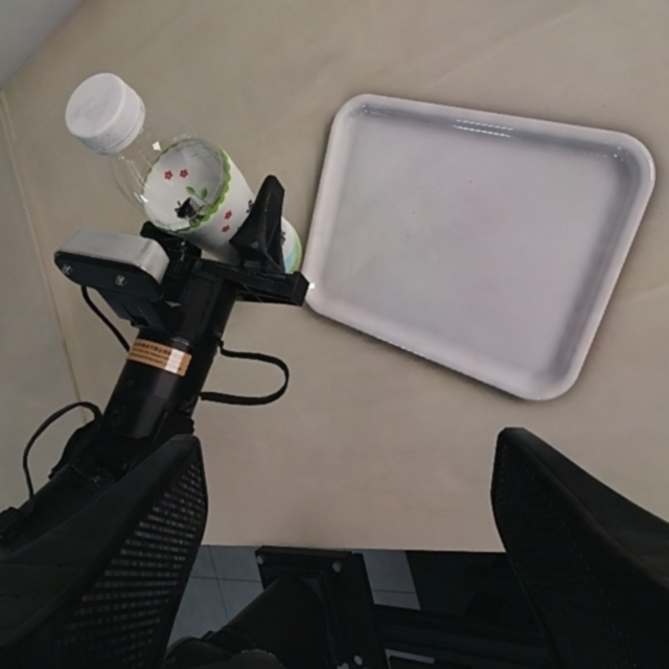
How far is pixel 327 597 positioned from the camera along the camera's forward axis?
509mm

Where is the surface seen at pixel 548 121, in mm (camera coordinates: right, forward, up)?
(151, 367, 150)

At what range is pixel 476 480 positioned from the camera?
17.63 inches

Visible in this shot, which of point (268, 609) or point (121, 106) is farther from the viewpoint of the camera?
point (268, 609)

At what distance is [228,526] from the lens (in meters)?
0.634

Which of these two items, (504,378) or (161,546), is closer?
(161,546)

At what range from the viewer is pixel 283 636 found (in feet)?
1.520

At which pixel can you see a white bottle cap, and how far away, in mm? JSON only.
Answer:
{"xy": [107, 101], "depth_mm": 276}

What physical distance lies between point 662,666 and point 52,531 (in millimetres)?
86

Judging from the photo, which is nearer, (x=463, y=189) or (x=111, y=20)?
(x=463, y=189)

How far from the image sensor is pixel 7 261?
0.830 m

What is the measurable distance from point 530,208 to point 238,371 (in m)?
0.350

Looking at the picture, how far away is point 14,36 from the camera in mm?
679

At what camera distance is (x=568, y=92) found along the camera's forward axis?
0.368 m

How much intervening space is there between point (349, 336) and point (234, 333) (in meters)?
0.152

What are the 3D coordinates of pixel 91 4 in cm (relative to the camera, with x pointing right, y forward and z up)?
(-29.8, 64.0, 40.5)

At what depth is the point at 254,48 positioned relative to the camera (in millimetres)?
513

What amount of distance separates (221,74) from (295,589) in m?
0.525

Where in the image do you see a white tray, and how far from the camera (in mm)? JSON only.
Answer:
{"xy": [459, 203], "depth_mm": 418}
